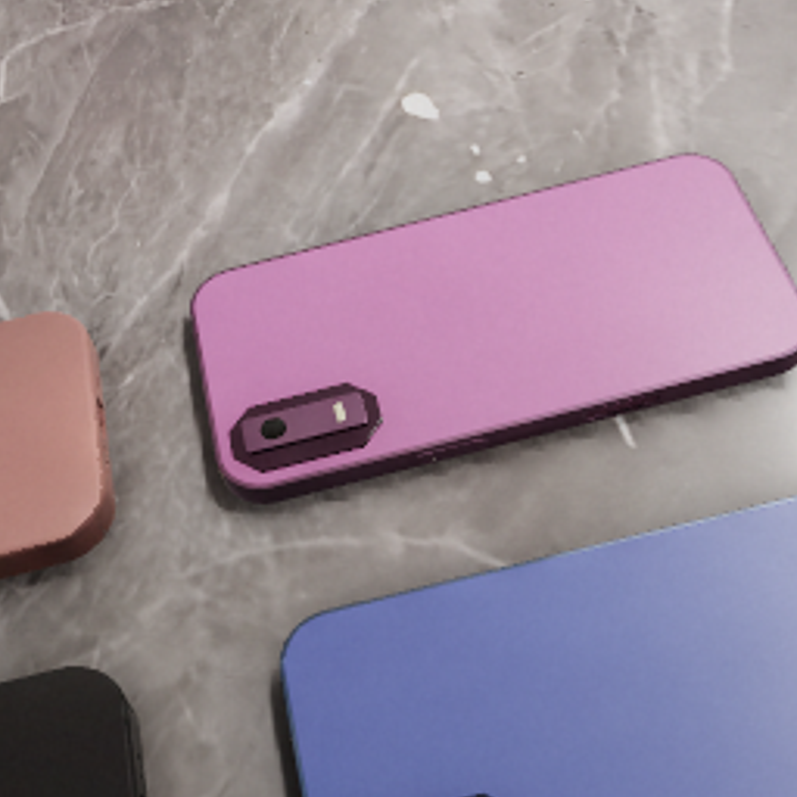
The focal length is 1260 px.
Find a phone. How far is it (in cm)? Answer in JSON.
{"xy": [630, 272], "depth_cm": 31.9}
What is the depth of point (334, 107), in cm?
38.3
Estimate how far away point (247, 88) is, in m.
0.394
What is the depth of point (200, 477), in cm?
31.2
